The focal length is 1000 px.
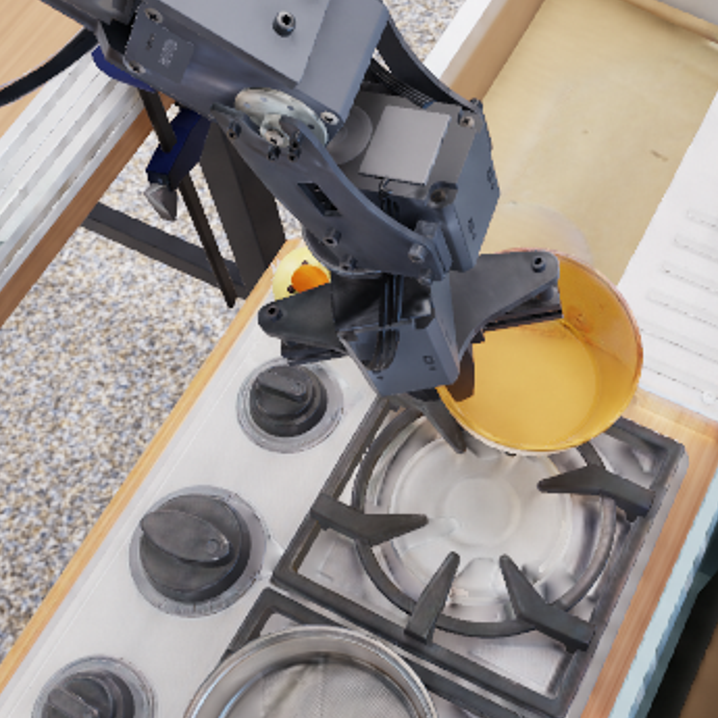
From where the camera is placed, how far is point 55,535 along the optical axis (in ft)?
3.385

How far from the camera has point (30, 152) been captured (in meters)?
0.543

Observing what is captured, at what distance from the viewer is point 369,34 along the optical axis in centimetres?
23.1

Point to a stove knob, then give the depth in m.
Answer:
[105,716], 0.397 m

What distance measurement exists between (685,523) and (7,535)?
0.786 meters

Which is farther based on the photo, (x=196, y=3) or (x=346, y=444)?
(x=346, y=444)

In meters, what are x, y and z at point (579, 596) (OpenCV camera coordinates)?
(0.091, 0.098, 0.401)

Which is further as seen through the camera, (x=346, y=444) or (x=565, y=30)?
(x=565, y=30)

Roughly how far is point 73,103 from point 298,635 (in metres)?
0.323

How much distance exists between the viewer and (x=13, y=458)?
1.076 m

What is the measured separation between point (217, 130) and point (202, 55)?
520mm

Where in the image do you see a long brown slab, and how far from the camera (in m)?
[706,669], 0.276 m

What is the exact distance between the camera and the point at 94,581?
43.9cm

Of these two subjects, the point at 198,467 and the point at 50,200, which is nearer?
the point at 198,467

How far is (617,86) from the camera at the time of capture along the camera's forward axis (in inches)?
26.84

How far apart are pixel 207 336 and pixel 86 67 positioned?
1.856 ft

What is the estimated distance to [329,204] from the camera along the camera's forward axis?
266mm

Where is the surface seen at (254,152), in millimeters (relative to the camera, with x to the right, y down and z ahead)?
(-23, -47, 243)

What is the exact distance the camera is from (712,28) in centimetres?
68.3
